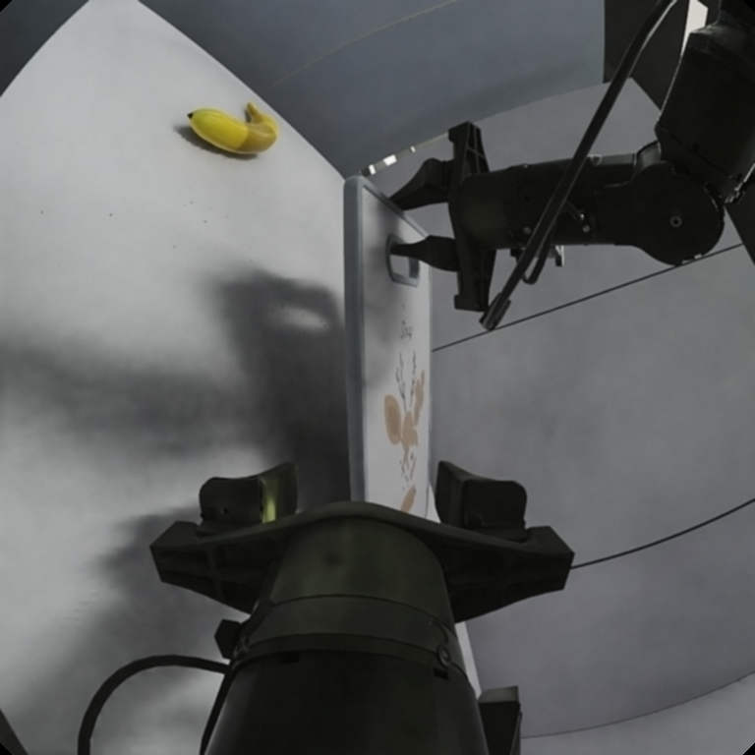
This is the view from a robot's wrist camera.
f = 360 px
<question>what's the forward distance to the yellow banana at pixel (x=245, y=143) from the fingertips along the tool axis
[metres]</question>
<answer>0.160 meters.</answer>
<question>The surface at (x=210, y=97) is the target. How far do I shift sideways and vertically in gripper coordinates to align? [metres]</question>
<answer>0.191 meters left; 0.363 meters up.</answer>
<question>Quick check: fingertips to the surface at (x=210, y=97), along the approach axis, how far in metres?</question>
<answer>0.173 meters.</answer>
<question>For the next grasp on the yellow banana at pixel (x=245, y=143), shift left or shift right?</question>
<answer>Left.</answer>
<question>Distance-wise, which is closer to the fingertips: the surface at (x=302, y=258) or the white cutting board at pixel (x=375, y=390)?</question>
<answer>The white cutting board at pixel (x=375, y=390).</answer>
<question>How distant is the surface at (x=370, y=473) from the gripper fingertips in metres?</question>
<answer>0.059 meters.</answer>
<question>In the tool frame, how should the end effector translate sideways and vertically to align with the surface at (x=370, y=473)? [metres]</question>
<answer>0.002 meters right; 0.024 meters down.</answer>
